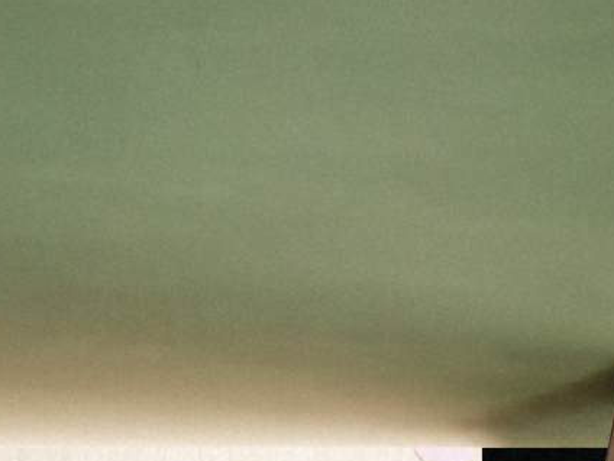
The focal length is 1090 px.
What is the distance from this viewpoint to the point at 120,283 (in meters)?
0.133

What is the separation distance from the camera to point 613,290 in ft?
0.441

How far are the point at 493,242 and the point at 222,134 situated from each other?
0.035 m

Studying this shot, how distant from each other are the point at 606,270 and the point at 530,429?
40 millimetres

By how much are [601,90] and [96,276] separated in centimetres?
6.2

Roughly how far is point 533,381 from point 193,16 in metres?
0.069

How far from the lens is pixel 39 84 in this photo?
118mm

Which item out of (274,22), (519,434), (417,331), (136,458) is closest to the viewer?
(274,22)

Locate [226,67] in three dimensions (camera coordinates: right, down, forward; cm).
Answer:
(-0.9, -1.8, 11.8)

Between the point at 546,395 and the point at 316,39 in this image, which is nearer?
the point at 316,39

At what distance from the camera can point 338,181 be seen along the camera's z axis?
0.125 metres

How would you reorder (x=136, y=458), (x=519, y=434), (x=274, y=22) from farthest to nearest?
(x=136, y=458) → (x=519, y=434) → (x=274, y=22)

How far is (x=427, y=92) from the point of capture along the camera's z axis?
12.0cm

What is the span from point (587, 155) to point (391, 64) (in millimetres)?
25

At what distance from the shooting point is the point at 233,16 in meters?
0.116

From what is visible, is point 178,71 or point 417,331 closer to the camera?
point 178,71

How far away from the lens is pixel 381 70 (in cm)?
11.9

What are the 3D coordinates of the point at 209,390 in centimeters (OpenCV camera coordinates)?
(-1.3, 2.2, 15.0)

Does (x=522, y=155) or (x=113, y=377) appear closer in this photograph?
(x=522, y=155)

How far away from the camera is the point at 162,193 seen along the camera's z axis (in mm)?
125

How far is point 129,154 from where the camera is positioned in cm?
12.2

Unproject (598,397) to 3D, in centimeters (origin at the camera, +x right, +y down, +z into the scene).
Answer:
(4.0, 2.3, 15.2)
